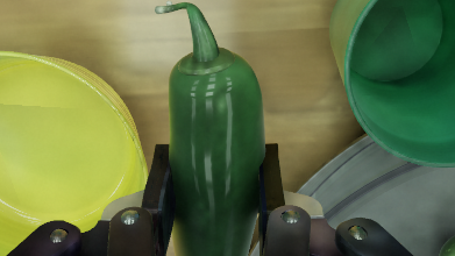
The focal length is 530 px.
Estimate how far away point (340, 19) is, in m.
0.216
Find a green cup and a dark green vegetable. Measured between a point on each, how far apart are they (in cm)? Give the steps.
Green cup: at (450, 82), depth: about 23.5 cm
Dark green vegetable: at (219, 190), depth: about 16.5 cm
Offset across the image: about 10.6 cm
Depth offset = 23.5 - 16.5 = 7.0 cm
Straight-line distance = sqrt(offset across the image^2 + depth offset^2) = sqrt(10.6^2 + 7.0^2) = 12.7 cm
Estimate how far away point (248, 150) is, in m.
0.166
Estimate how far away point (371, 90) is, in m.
0.246
